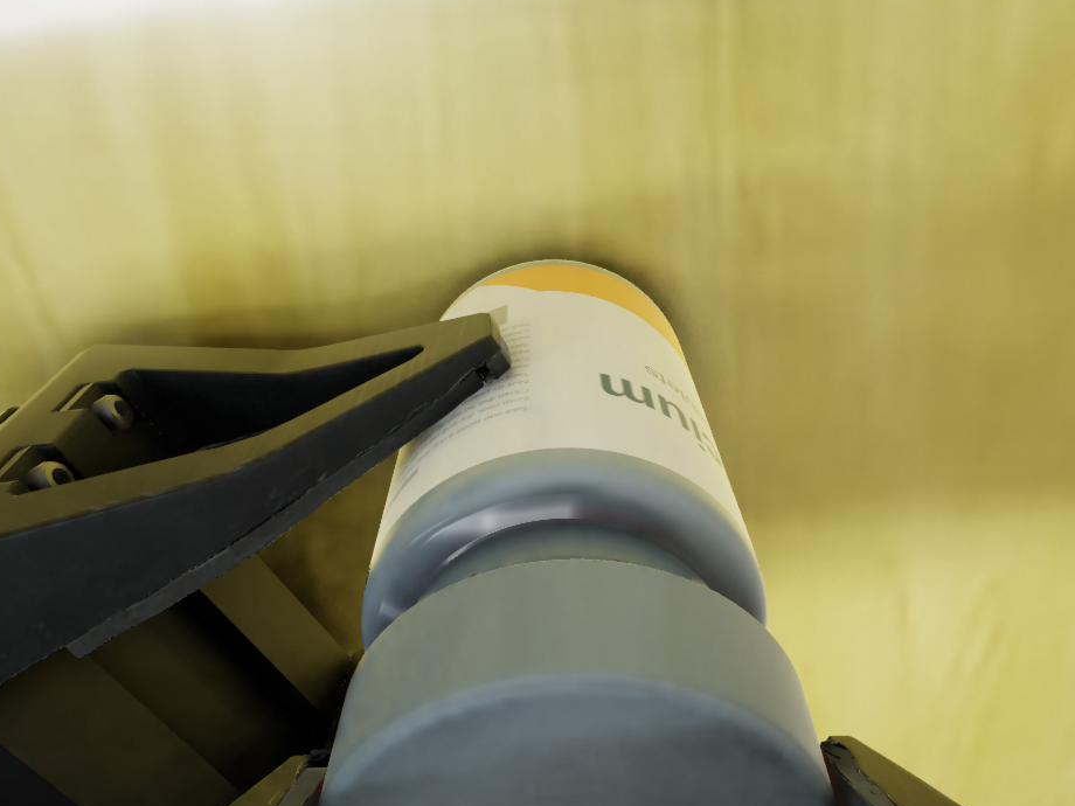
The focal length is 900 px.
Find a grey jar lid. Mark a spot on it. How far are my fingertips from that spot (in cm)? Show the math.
Where the fingertips would meet: pixel (573, 793), depth ≈ 9.6 cm
Grey jar lid: pixel (625, 723), depth ≈ 7.4 cm
Forward = object depth - fingertip depth = 7.4 - 9.6 = -2.2 cm
Right of the fingertips ≈ 0.4 cm
Down from the fingertips ≈ -1.4 cm
Straight-line distance = √(forward² + right² + down²) = √((-2.2)² + 0.4² + (-1.4)²) = 2.6 cm
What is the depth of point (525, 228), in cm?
16.2
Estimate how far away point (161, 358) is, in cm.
14.8
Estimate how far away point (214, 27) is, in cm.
14.5
